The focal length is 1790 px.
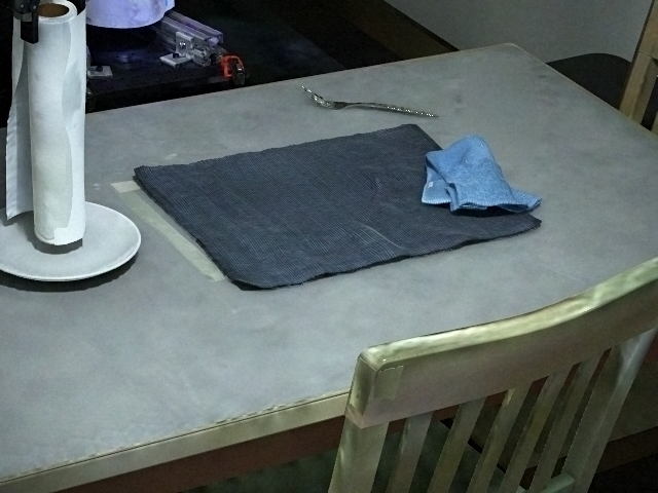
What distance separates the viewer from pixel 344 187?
91.71 inches

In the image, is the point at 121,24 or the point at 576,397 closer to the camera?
the point at 576,397

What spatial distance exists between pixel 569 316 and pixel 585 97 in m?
0.87

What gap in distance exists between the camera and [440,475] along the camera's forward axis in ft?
6.42

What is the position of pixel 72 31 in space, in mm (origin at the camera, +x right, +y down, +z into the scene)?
(-283, -238, 1974)

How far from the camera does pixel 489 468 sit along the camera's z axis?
200.4cm

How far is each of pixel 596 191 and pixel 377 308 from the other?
0.45 m

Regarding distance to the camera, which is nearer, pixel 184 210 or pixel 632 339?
pixel 632 339

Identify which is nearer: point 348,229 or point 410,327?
point 410,327

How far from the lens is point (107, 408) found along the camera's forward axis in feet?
6.11

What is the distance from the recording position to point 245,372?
1936 mm

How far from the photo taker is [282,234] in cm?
220.3

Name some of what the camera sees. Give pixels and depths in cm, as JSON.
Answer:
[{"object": "blue cloth", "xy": [450, 166], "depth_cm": 234.0}, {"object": "silver fork", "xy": [337, 107], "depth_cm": 255.0}, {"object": "white paper towel roll", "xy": [61, 73], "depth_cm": 198.6}, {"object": "dark blue placemat", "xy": [316, 214], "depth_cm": 226.0}]

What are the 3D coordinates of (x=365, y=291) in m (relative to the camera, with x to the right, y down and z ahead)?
(0.043, 0.053, 2.104)

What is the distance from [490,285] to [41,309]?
53.1cm

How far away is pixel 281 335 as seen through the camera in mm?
2007

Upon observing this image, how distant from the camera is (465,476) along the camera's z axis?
2.31 metres

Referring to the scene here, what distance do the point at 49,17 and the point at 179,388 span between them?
17.07 inches
